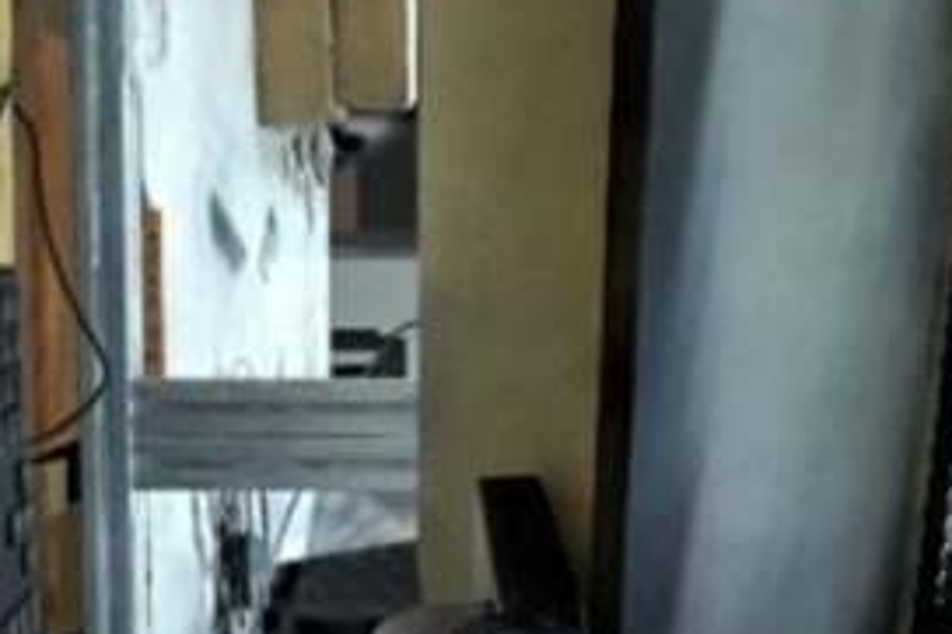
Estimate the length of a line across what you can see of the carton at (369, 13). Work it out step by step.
Actual size ~ 8.7 cm
Edge pixels: (329, 15), (416, 12)
Size in the image = sqrt((416 - 329)**2 + (15 - 12)**2) = 87 px
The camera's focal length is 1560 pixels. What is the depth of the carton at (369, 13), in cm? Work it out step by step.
Distance from the camera = focal length * actual size / size in the image = 1560 * 8.7 / 87 = 156.0 cm
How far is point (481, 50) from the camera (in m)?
0.22
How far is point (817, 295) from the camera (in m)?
0.13
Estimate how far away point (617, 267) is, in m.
0.13
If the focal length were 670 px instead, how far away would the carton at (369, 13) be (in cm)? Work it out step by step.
Distance from the camera = focal length * actual size / size in the image = 670 * 8.7 / 87 = 67.0 cm
